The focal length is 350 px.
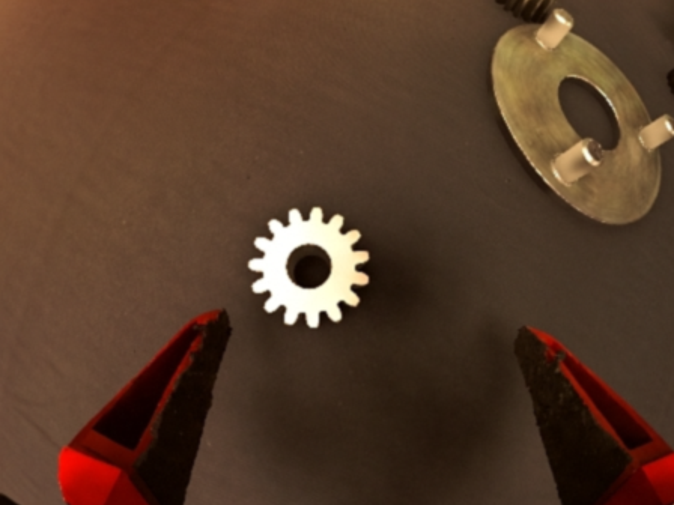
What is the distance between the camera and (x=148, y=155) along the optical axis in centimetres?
14.8

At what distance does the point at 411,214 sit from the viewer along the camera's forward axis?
0.483 ft

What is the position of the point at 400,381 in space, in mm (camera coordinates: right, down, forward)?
(27, 54, 136)

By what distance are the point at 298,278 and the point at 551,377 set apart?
0.101 meters

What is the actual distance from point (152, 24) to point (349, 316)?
208mm

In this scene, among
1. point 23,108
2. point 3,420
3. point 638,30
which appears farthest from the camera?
point 638,30

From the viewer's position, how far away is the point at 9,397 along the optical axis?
125 millimetres

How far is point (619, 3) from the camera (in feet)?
0.620

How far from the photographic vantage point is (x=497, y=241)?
0.147 meters

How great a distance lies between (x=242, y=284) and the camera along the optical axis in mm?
140

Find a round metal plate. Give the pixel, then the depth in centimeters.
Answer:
(631, 176), 14.8 centimeters

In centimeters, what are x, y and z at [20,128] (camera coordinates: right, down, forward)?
(-20.9, -8.2, 15.0)

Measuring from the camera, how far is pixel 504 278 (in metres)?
0.144

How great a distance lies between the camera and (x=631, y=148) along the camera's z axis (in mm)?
151

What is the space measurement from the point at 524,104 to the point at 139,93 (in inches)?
8.08

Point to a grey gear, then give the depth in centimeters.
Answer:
(339, 262), 11.8 centimeters

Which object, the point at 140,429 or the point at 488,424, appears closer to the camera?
the point at 140,429

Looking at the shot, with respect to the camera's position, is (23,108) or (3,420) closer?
(3,420)

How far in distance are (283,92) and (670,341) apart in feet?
0.895
